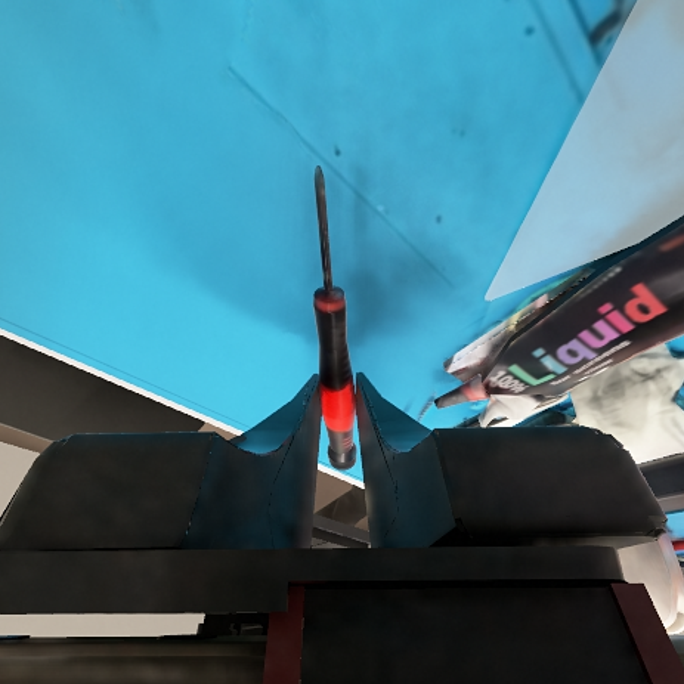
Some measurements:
From where this photo was taken, how far away is the black glue tube at x=566, y=352 (millimeters)? Number only.
136
Of the two, the packet at x=492, y=340 and the spot at pixel x=494, y=209, which one is farther back?
packet at x=492, y=340
Let me know the depth of the spot at pixel x=146, y=374. Measure in millimeters. Number only.
189
Range to the spot at pixel x=158, y=178 (millimeters)? Number only.
114
Can you tell me which is farther away, the spot at pixel x=141, y=398 or the spot at pixel x=662, y=451?
spot at pixel x=141, y=398
